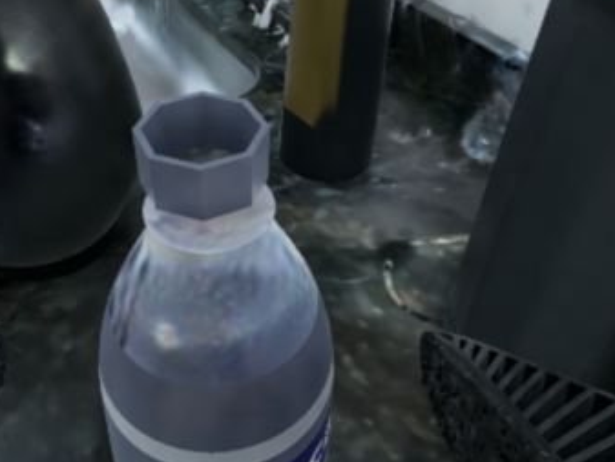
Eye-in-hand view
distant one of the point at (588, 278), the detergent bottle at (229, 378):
point at (588, 278)
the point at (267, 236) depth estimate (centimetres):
11.0
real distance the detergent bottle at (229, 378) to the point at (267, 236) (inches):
1.1
